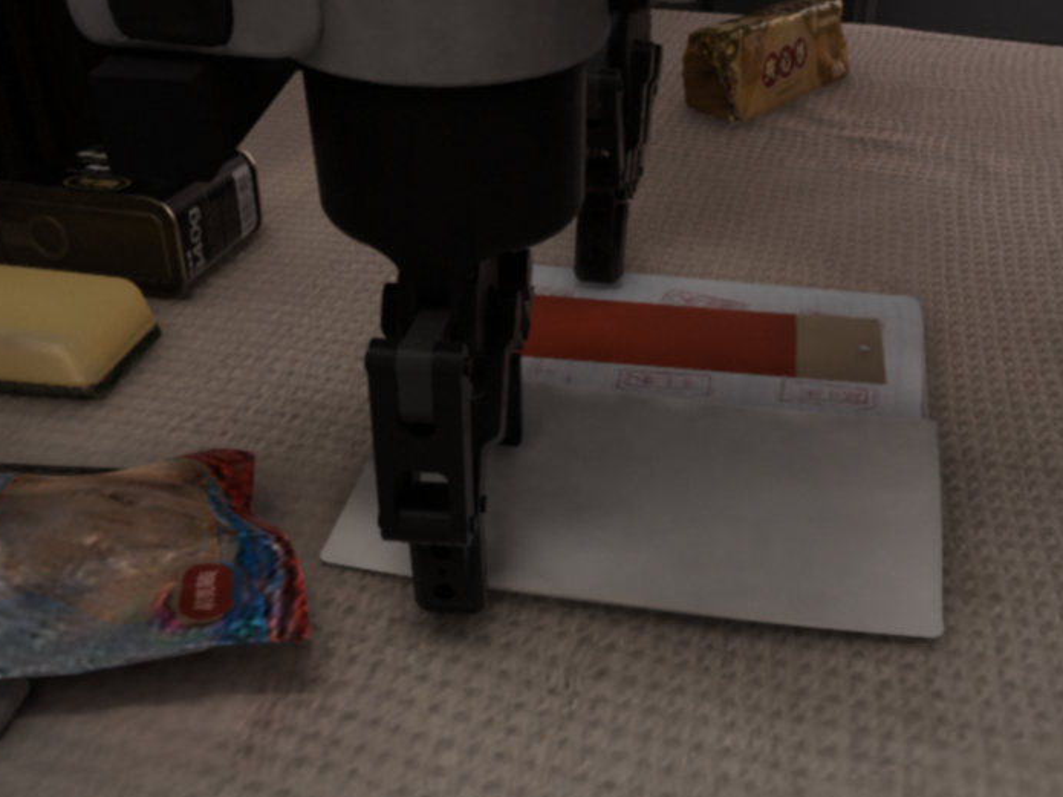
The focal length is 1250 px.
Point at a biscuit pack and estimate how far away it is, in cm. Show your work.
Pixel: (809, 40)
Opposite edges: (750, 13), (781, 105)
Size in pixels = sqrt((781 - 750)^2 + (105 - 13)^2) = 97 px
Real size: about 7.0 cm
Distance from the camera = focal length * real size / size in pixels = 1250 * 7.0 / 97 = 90.2 cm
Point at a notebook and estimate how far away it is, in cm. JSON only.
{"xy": [744, 542], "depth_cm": 42.6}
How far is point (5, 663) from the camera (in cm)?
33.8
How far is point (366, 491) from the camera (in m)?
0.441
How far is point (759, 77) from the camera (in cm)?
84.8
